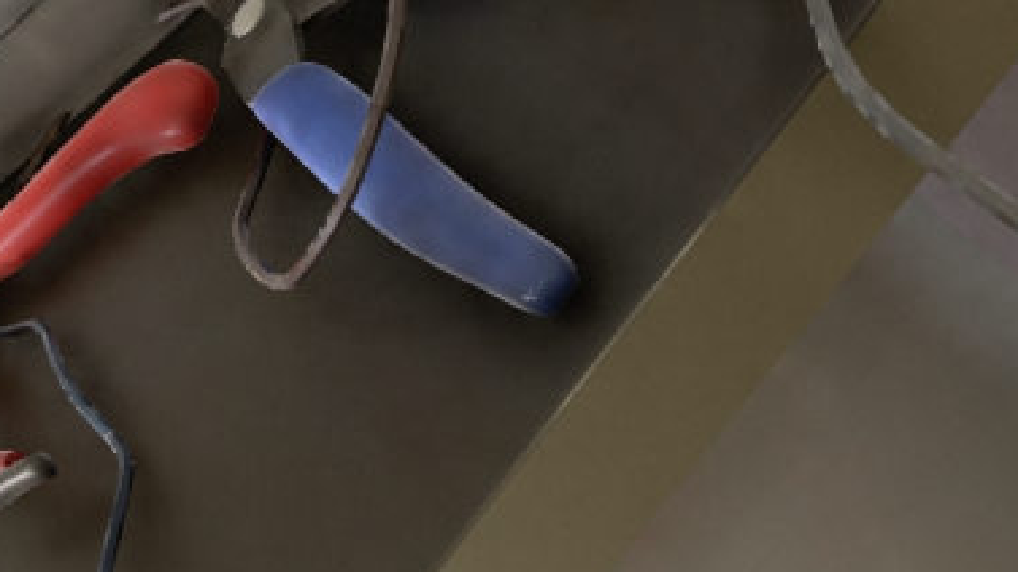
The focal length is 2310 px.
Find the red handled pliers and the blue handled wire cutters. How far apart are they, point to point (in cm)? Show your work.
Red handled pliers: pixel (130, 120), depth ≈ 39.0 cm
Blue handled wire cutters: pixel (417, 211), depth ≈ 31.9 cm
Gap in the image plane ≈ 5.3 cm
Depth gap = 39.0 - 31.9 = 7.1 cm
Distance = √(gap in the image plane² + depth gap²) = √(5.3² + 7.1²) = 8.9 cm
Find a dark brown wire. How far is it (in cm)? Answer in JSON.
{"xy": [357, 176], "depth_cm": 30.7}
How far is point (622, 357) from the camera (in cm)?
29.0
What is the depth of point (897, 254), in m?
0.989
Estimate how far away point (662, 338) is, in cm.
29.0
